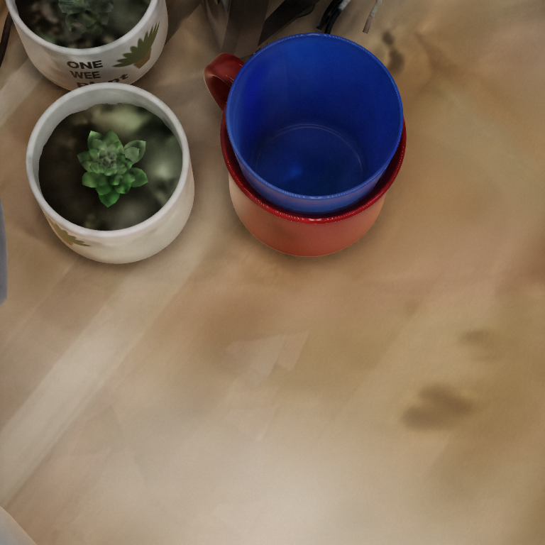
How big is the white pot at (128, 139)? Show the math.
Real span: about 9.2 cm
Edge pixels: (72, 90), (154, 254)
Span in the image = sqrt((154 - 72)^2 + (254 - 90)^2) = 183 px
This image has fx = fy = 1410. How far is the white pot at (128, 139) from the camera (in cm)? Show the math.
Distance from the camera = focal length * real span / span in the image = 1410 * 9.2 / 183 = 70.9 cm
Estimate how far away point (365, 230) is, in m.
0.724
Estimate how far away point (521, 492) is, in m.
0.706
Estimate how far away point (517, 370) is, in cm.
72.2
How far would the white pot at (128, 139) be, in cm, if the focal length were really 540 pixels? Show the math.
Distance from the camera = focal length * real span / span in the image = 540 * 9.2 / 183 = 27.1 cm
